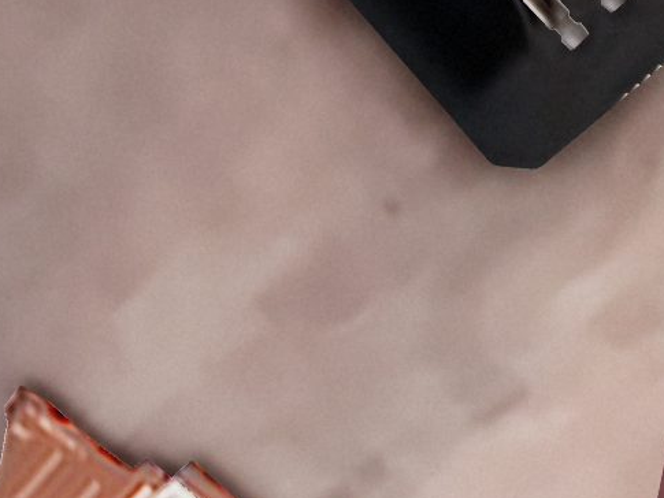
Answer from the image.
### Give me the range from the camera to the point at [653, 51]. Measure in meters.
It's roughly 0.136 meters from the lens.

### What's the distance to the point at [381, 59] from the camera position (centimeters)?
About 16.1 centimeters.

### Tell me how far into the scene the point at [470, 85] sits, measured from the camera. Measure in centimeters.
About 14.5 centimeters.

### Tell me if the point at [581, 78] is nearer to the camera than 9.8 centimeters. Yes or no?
no

